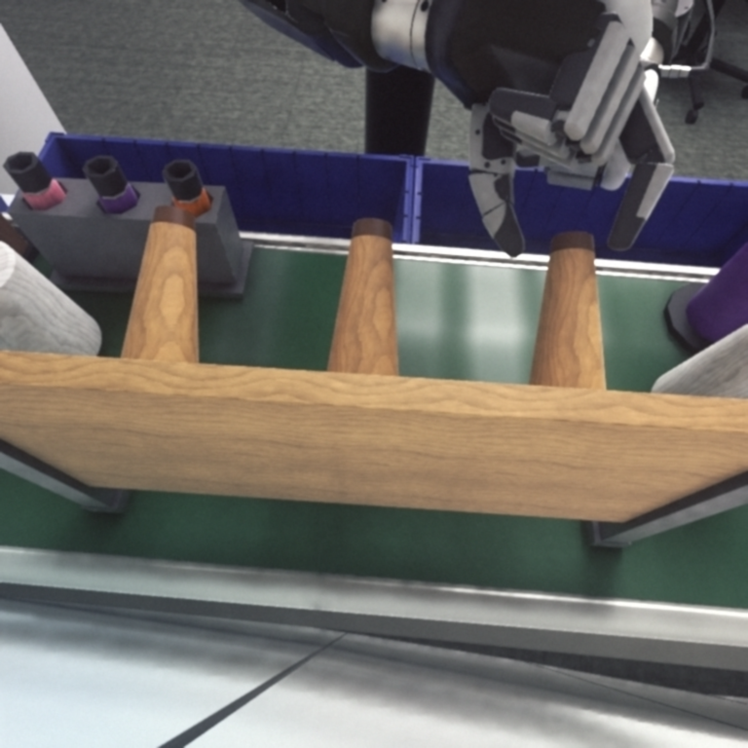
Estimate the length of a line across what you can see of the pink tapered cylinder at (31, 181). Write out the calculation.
True span: about 2.4 cm
Endpoints: (20, 189), (47, 171)
Span in pixels = sqrt((47 - 20)^2 + (189 - 171)^2) = 32 px
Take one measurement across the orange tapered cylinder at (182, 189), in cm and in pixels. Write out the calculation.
True span: about 2.4 cm
Endpoints: (172, 194), (201, 182)
Span in pixels = sqrt((201 - 172)^2 + (194 - 182)^2) = 31 px
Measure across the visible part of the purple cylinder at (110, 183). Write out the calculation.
True span: about 2.4 cm
Endpoints: (96, 192), (124, 176)
Span in pixels = sqrt((124 - 96)^2 + (192 - 176)^2) = 32 px
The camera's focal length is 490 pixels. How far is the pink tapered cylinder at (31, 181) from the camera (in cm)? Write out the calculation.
Depth = focal length * true span / span in pixels = 490 * 2.4 / 32 = 36.8 cm
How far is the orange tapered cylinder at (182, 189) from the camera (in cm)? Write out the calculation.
Depth = focal length * true span / span in pixels = 490 * 2.4 / 31 = 37.9 cm
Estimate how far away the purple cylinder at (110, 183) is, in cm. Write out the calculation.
Depth = focal length * true span / span in pixels = 490 * 2.4 / 32 = 36.8 cm
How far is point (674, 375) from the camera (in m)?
0.385
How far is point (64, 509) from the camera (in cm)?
36.6
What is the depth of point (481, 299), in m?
0.465
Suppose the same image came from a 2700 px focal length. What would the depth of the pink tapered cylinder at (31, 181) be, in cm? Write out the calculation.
Depth = focal length * true span / span in pixels = 2700 * 2.4 / 32 = 202.5 cm
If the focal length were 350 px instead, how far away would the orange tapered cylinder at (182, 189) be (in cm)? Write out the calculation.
Depth = focal length * true span / span in pixels = 350 * 2.4 / 31 = 27.1 cm
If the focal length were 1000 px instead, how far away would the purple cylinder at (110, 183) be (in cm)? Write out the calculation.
Depth = focal length * true span / span in pixels = 1000 * 2.4 / 32 = 75.0 cm
